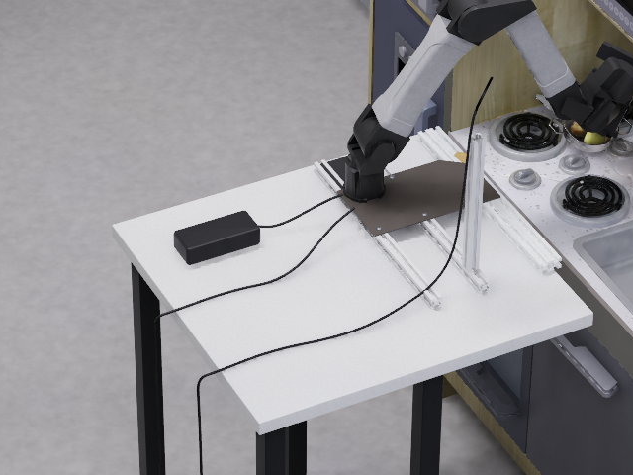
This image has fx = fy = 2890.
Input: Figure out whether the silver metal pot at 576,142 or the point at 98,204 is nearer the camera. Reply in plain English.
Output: Of the two, the point at 98,204 and the silver metal pot at 576,142, the one nearest the camera is the silver metal pot at 576,142.
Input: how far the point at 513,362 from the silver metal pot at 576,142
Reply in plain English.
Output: Measured in 3D, the distance from the point at 513,362 to the silver metal pot at 576,142 is 0.41 m.
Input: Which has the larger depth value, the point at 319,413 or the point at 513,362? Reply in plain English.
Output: Between the point at 319,413 and the point at 513,362, the object deeper in the scene is the point at 513,362.
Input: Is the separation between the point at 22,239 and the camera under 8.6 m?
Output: yes
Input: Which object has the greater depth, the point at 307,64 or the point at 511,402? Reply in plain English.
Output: Of the point at 307,64 and the point at 511,402, the one with the larger depth is the point at 307,64.
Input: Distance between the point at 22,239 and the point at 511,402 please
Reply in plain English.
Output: The distance from the point at 22,239 to the point at 511,402 is 1.17 m.
